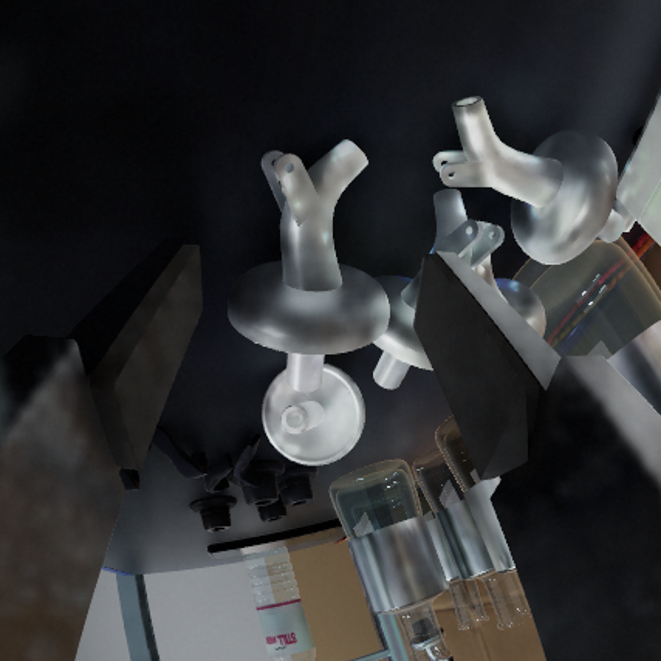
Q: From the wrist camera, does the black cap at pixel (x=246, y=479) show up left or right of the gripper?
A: left
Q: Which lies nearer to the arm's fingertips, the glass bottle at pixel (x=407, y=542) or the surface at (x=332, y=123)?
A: the surface at (x=332, y=123)
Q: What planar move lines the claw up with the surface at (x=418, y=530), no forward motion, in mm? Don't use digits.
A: seventy-seven millimetres to the right / two hundred twelve millimetres down
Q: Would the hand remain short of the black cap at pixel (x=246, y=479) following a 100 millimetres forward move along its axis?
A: no
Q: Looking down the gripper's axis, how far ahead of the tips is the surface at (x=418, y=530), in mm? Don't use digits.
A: sixty-seven millimetres
